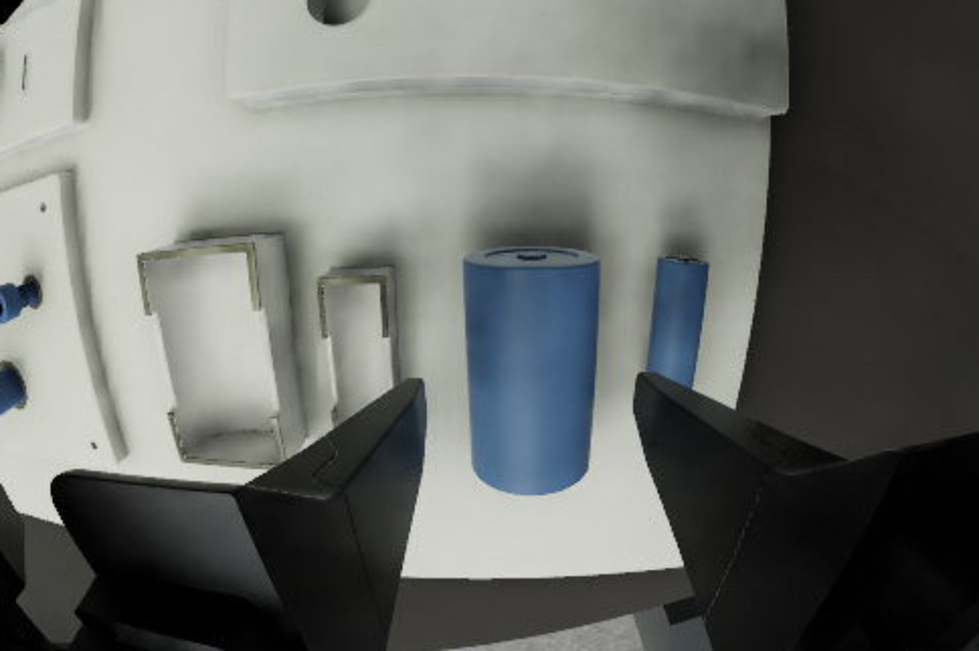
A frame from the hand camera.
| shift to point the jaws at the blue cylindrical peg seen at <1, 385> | Left: 19.9 cm and down: 0.5 cm. |
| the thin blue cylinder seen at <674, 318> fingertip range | 4.6 cm. |
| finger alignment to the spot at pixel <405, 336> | Left: 3.3 cm and up: 0.2 cm. |
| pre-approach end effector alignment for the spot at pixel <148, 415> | Left: 13.4 cm and down: 2.6 cm. |
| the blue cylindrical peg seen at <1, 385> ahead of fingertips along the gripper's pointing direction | 1.1 cm. |
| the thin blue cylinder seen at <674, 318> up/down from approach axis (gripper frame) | Up: 1.3 cm. |
